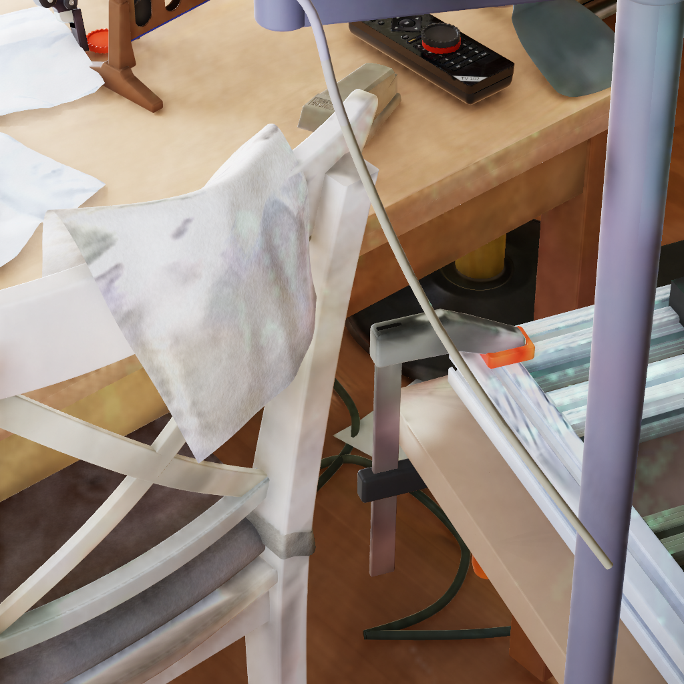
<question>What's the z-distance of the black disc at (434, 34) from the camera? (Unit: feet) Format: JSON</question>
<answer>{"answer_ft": 6.0}</answer>
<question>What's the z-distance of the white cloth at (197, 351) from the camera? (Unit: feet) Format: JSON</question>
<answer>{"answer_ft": 4.6}</answer>
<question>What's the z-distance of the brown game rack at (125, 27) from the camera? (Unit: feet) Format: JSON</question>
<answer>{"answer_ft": 5.9}</answer>
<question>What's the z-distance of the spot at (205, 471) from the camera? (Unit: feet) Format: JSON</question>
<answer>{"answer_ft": 5.4}</answer>
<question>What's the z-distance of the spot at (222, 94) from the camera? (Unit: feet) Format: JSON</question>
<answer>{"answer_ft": 6.0}</answer>
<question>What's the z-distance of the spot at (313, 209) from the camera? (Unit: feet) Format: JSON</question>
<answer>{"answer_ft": 5.0}</answer>
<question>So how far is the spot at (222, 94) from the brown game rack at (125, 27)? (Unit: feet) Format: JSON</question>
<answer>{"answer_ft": 0.3}</answer>
